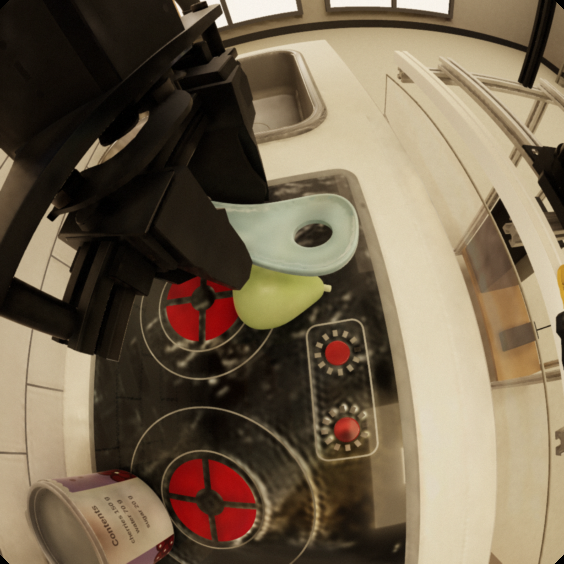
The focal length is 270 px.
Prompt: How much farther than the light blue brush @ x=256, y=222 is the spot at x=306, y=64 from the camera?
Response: About 6.4 inches

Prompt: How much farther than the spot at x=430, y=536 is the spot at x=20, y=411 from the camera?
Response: About 1.0 inches

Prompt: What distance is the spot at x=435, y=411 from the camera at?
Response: About 4.2 inches

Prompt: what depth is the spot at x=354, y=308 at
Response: About 5.2 inches

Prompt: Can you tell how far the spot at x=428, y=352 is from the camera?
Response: About 4.7 inches

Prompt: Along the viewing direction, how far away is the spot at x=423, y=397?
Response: About 4.3 inches

